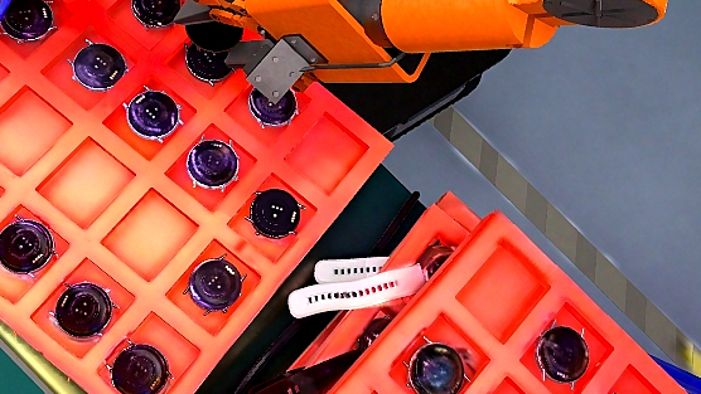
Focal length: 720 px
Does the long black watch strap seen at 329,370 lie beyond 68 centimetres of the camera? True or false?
False.
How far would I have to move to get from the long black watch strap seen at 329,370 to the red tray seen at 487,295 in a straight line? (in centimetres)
Approx. 13.6 centimetres.
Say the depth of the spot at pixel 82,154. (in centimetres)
Approx. 61.0 centimetres.
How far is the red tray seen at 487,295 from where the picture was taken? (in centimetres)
Approx. 56.9 centimetres.
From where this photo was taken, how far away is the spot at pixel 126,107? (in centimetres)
Approx. 62.2 centimetres.
